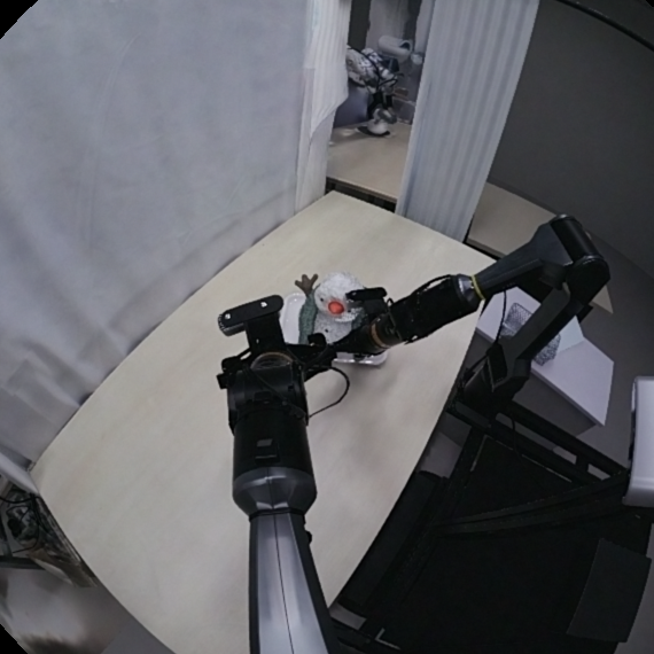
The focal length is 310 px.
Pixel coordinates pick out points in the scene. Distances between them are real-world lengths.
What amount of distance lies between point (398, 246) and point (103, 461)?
1.040m

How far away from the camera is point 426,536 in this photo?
18.87 inches

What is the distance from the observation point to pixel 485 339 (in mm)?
861

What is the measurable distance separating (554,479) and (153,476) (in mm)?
894

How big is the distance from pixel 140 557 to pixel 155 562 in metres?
0.035

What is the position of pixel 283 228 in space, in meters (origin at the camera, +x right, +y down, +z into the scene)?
(-0.148, -0.334, 1.014)

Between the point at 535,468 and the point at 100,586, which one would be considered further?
the point at 100,586

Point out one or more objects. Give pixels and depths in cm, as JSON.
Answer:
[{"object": "dark box", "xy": [602, 563], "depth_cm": 32.6}]

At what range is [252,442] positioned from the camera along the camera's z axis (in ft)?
0.620

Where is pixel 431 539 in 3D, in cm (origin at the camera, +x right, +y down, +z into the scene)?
(19.8, 41.1, 47.5)

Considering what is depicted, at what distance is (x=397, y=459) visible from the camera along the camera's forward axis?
0.575m

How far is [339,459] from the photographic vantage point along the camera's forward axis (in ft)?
1.881

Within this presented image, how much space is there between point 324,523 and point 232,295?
61.0 centimetres

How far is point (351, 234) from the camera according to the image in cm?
101.1

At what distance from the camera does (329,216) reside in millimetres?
1074

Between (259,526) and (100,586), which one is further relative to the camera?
(100,586)

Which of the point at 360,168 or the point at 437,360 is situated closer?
the point at 437,360

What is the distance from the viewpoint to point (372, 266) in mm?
916
